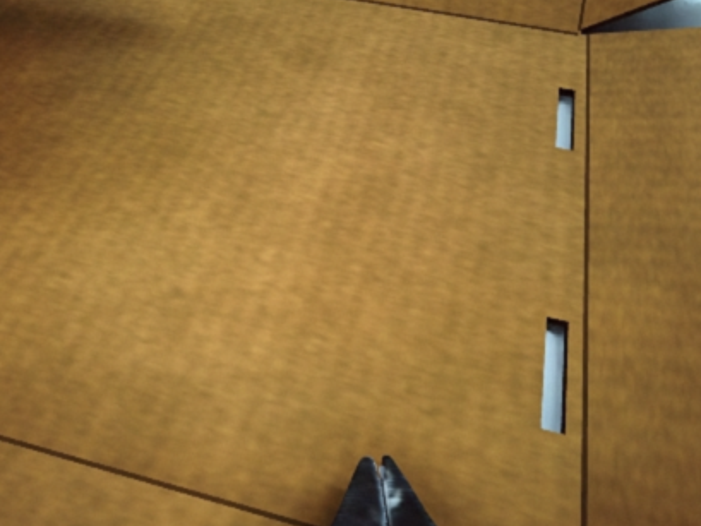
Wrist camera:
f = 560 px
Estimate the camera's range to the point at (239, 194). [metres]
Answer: approximately 0.140 m
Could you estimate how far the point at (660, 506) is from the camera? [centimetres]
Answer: approximately 10.1 cm
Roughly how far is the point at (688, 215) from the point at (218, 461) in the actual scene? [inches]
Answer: approximately 4.6 in
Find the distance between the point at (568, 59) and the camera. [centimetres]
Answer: approximately 17.3 cm
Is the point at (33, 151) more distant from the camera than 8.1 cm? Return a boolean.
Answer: true
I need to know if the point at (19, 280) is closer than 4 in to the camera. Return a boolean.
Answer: false
